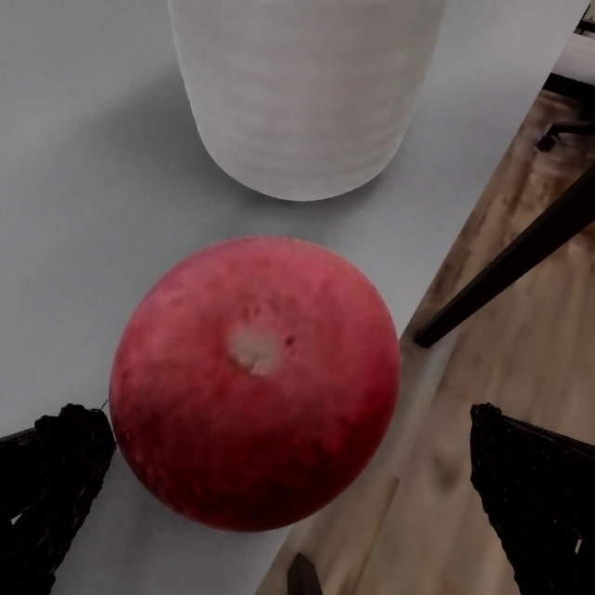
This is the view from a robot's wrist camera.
Say how much deeper the swivel chair at 553,140 sits than point 86,262. Answer: 1129mm
Please report the distance between the lens and the red apple at 242,379. Answer: 66mm
depth check: point 321,271 vs point 283,194, which is farther Answer: point 283,194
